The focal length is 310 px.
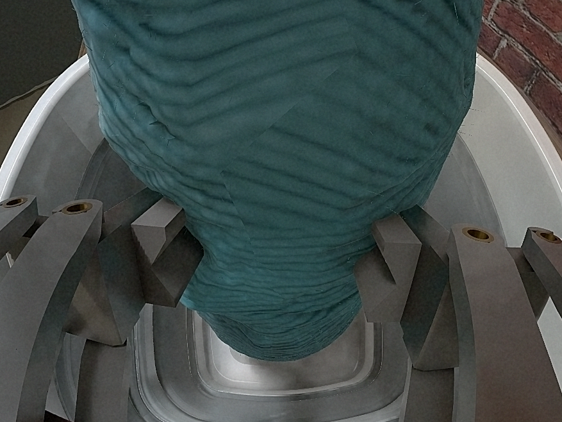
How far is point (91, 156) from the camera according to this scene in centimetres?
14.1

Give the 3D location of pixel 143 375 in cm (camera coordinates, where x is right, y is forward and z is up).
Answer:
(-7.7, 14.8, -9.2)

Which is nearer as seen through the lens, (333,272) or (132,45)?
(132,45)

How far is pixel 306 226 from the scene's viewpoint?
6.4cm

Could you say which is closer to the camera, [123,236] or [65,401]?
[123,236]

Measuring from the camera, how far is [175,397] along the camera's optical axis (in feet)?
0.538

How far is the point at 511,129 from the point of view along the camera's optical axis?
0.113 meters

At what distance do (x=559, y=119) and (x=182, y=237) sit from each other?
60.2cm

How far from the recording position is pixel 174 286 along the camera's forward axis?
0.213ft

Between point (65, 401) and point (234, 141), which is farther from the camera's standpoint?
point (65, 401)

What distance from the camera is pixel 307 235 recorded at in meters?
0.066

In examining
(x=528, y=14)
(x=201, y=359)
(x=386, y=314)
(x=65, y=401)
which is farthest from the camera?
(x=528, y=14)

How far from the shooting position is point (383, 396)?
0.170 m

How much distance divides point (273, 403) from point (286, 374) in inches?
1.81

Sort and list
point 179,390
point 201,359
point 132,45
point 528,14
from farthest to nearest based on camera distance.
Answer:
point 528,14 > point 201,359 > point 179,390 > point 132,45

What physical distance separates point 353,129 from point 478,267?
2.7 cm

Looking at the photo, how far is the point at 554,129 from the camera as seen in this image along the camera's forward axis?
15.19 inches

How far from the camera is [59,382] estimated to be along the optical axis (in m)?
0.093

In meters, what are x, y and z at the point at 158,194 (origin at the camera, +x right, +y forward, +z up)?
(-0.030, 0.072, 0.004)

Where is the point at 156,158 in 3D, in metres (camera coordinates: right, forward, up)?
(-0.024, 0.057, 0.010)

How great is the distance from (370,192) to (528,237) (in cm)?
3.4

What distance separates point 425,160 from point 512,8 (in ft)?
1.938
